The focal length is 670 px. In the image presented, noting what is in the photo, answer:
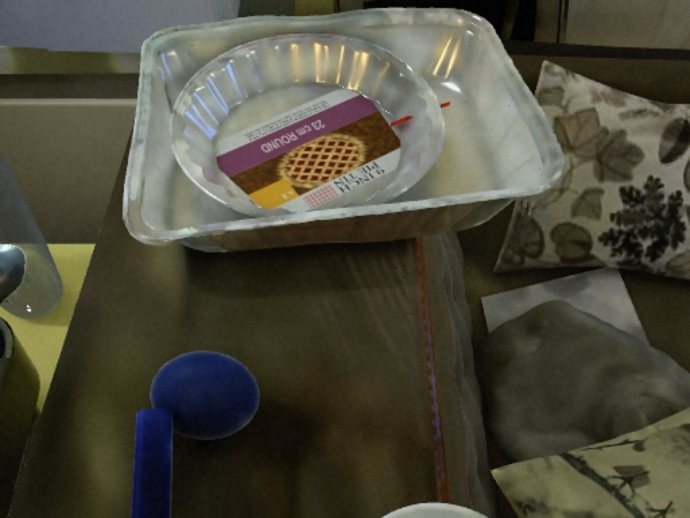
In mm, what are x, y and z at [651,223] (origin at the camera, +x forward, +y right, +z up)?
(1229, 563, 66)

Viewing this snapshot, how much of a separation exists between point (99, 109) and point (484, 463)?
826 mm

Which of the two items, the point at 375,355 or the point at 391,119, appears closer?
the point at 375,355

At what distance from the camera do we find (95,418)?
1.430 feet

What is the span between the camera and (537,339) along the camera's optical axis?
3.666 feet

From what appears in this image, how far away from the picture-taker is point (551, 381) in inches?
43.16

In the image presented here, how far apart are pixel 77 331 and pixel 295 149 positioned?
23.5 centimetres

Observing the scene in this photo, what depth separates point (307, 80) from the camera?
640 millimetres

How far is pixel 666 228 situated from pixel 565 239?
0.183 meters

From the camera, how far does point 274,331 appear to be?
0.484m

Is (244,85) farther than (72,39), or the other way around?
(72,39)

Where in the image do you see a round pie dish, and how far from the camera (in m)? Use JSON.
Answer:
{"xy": [239, 142], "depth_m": 0.590}

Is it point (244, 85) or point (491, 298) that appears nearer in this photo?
point (244, 85)

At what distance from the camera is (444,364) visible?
2.908 feet

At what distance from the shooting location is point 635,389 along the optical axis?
1.081m

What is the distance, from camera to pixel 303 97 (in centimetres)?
62.8

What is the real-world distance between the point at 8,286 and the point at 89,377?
91mm

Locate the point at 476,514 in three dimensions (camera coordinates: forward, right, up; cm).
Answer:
(29.0, 5.7, -11.1)
